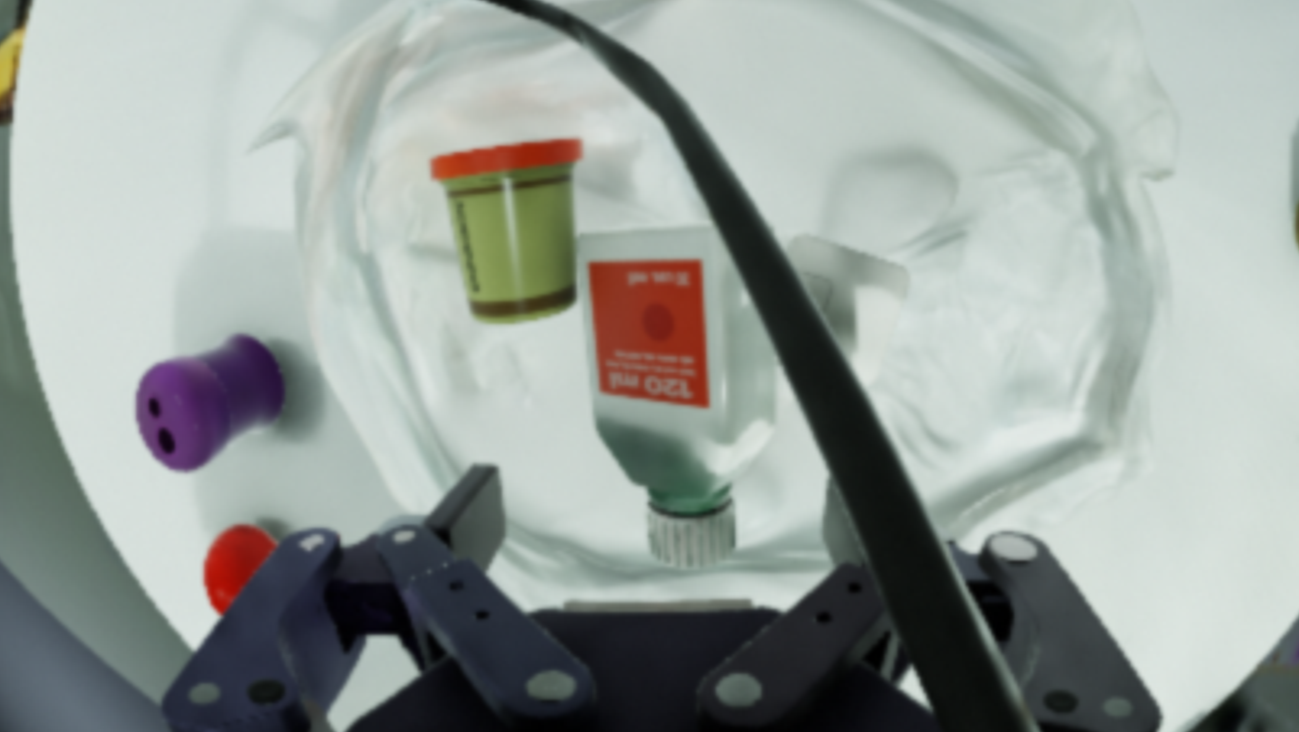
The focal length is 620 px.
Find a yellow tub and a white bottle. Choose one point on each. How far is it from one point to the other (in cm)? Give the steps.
Yellow tub: pixel (516, 225), depth ≈ 17.4 cm
White bottle: pixel (720, 387), depth ≈ 17.3 cm
Gap across the image ≈ 7.7 cm
Depth gap = 17.4 − 17.3 = 0.1 cm
Total distance = √(gap across the image² + depth gap²) = √(7.7² + 0.1²) = 7.7 cm
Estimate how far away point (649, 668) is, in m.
0.080
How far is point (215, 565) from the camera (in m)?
0.217
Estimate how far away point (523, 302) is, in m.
0.185
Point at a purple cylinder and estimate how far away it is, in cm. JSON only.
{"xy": [260, 377], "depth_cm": 21.9}
